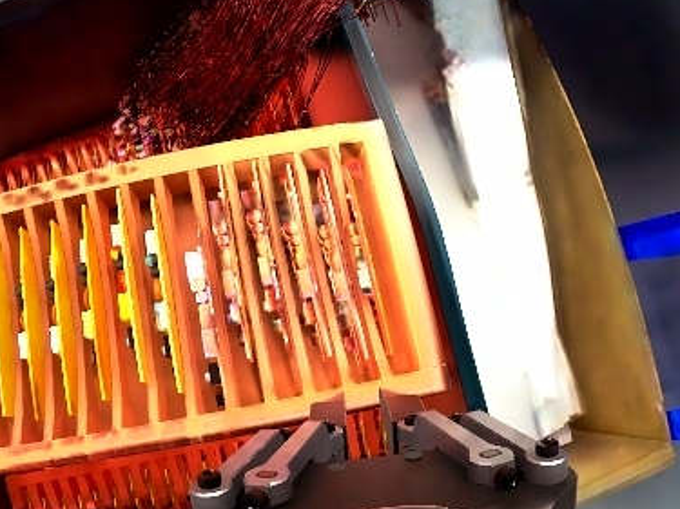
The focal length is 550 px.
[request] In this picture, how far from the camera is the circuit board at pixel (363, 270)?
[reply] 284 mm
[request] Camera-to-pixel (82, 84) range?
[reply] 466 mm
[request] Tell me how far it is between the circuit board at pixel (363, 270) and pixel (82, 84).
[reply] 355 mm
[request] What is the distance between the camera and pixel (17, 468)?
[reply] 225 mm
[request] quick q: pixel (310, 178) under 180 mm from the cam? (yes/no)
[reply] no
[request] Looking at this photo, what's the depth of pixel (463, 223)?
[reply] 680 mm
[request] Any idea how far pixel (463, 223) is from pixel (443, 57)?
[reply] 214 mm
